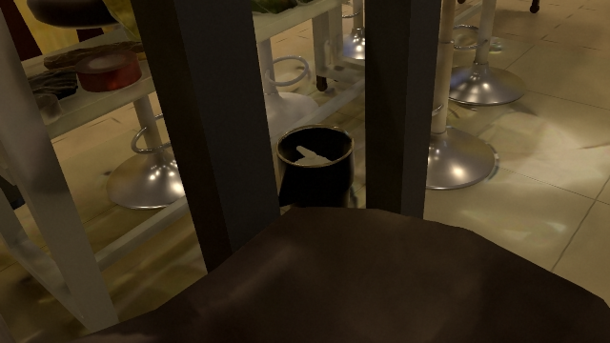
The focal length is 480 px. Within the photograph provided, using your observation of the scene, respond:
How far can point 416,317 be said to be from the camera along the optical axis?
65.2cm

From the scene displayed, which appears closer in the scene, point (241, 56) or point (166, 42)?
point (166, 42)

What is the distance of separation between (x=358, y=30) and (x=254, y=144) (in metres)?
1.912

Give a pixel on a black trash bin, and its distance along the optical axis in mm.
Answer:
(331,165), 1252 mm

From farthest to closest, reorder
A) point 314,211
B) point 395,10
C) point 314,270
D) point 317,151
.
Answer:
point 317,151 → point 395,10 → point 314,211 → point 314,270

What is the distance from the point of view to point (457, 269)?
2.239ft

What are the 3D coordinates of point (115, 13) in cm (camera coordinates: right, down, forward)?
(-44.7, -37.2, 112.6)

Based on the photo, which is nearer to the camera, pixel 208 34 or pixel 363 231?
pixel 208 34

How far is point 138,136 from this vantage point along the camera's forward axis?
5.004 ft

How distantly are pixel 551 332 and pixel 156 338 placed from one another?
1.560ft

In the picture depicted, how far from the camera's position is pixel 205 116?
0.657 meters

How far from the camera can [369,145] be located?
3.879 ft

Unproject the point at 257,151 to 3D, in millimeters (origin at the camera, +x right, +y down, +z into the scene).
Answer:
(-75, -32, 756)

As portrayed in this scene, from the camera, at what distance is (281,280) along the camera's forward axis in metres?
0.705

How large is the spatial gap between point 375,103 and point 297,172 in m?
0.290

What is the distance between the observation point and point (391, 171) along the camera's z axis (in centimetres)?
117.1

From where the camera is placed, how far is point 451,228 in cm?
72.8

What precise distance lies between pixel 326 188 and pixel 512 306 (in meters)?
0.704
